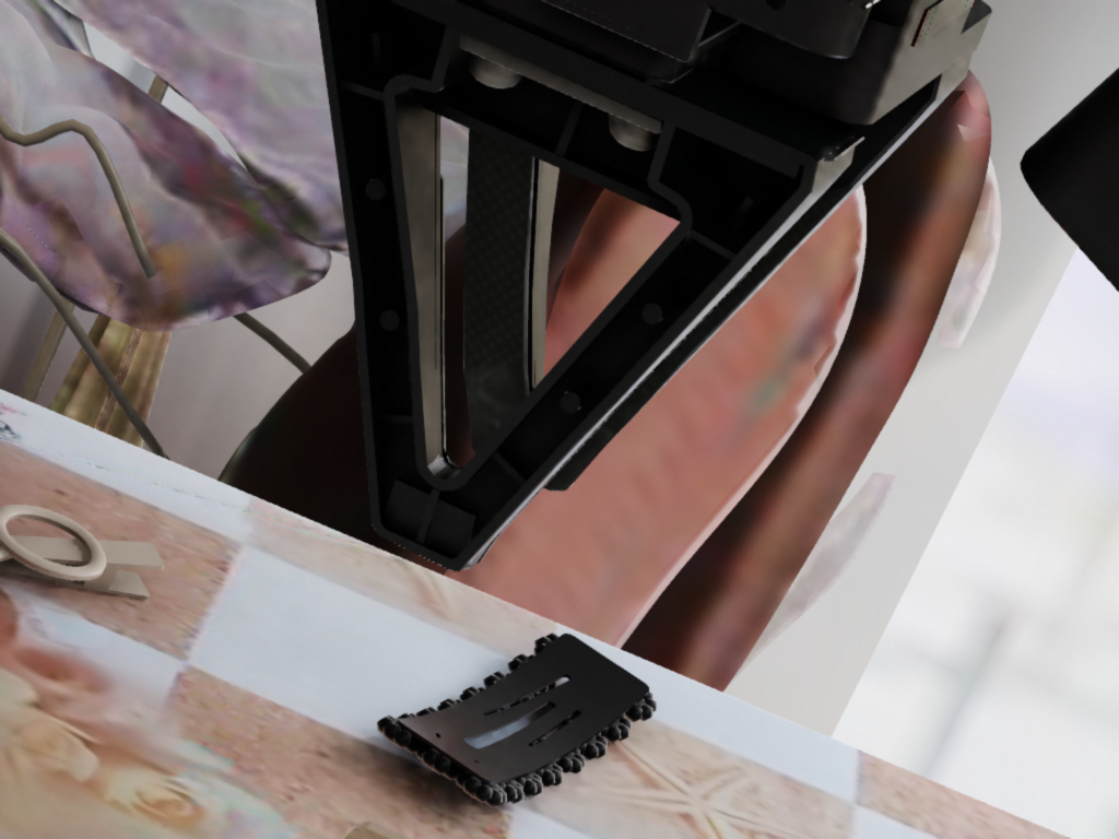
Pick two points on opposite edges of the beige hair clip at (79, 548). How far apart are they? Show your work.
Physical span: about 1.1 cm
Edges: (72, 586), (83, 527)
Span in pixels = sqrt((83 - 72)^2 + (586 - 527)^2) = 60 px
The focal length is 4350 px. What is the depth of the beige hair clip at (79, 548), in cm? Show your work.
Distance = focal length * physical span / span in pixels = 4350 * 1.1 / 60 = 79.8 cm
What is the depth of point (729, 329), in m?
1.140
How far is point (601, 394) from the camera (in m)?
0.550
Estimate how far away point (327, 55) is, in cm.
53.1
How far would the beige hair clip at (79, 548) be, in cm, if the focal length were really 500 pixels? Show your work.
Distance = focal length * physical span / span in pixels = 500 * 1.1 / 60 = 9.2 cm
